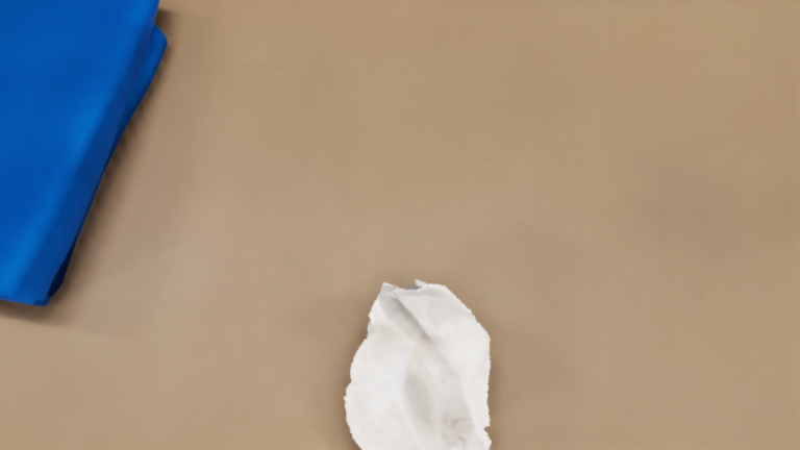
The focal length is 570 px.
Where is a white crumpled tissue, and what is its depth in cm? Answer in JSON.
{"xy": [423, 407], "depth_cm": 25.8}
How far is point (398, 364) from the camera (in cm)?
25.5
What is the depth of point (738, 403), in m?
0.28
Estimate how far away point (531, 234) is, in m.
0.30
